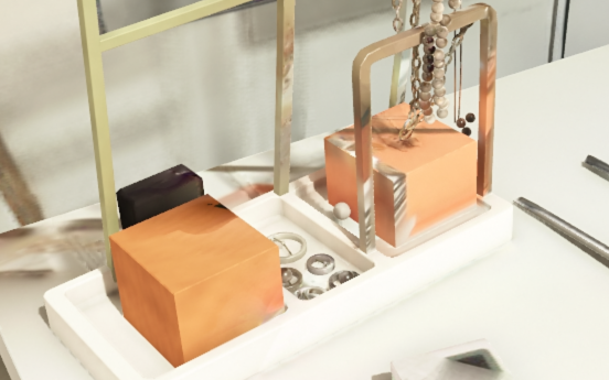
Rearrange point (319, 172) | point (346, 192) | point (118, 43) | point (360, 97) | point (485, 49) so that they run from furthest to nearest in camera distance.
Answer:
point (319, 172) → point (346, 192) → point (485, 49) → point (360, 97) → point (118, 43)

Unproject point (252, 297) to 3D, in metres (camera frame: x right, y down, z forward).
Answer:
(-0.021, 0.044, 0.460)

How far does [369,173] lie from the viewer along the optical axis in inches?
18.93

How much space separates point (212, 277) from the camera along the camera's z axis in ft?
1.450

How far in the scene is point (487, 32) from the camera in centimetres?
49.0

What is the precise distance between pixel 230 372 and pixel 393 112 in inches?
6.16

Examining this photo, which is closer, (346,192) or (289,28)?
(289,28)

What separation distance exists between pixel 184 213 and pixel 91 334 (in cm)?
6.4

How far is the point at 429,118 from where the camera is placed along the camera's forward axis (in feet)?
1.574

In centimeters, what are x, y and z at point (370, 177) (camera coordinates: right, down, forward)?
(2.8, -0.5, 48.2)

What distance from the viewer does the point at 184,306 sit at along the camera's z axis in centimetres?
43.9

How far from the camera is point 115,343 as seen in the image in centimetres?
48.0

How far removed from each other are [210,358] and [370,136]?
0.112 m

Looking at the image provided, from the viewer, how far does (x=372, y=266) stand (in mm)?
499

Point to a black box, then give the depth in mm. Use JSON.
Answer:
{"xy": [141, 204], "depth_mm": 477}

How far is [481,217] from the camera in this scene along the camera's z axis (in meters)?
0.520

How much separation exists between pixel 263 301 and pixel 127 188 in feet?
0.254

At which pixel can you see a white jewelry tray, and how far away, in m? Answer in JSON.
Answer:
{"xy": [302, 212], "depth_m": 0.534}

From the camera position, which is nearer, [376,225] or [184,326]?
[184,326]
